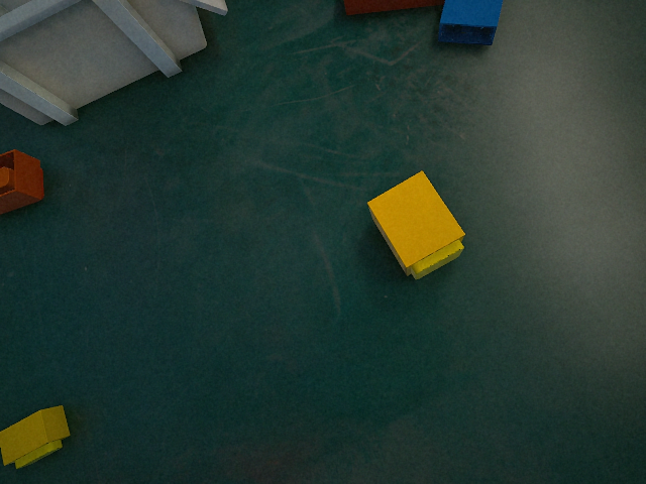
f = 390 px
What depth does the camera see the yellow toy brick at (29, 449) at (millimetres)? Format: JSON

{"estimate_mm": 228}

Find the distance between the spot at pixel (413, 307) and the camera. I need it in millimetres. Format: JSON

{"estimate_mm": 214}

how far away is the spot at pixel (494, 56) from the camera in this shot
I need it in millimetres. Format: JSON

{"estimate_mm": 234}

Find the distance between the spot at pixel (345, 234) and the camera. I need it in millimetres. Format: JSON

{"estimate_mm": 231}

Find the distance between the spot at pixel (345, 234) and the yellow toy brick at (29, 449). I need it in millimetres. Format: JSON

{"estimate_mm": 222}

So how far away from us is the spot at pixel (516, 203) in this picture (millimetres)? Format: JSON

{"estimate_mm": 213}

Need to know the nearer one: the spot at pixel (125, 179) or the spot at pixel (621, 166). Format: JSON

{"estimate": "spot at pixel (621, 166)"}

